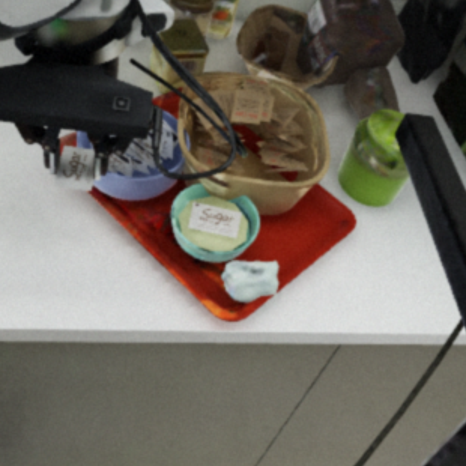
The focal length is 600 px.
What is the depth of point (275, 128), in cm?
84.6
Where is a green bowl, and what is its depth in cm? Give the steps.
Position in the image: (208, 245)
Opposite edges: (171, 214), (255, 236)
Size in the image = √((255 - 171)² + (236 - 214)²) = 87 px
Real size ≈ 10.6 cm
Depth = focal length × real size / size in the image = 600 × 10.6 / 87 = 73.1 cm
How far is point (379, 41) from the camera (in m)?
0.992
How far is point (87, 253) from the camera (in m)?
0.719
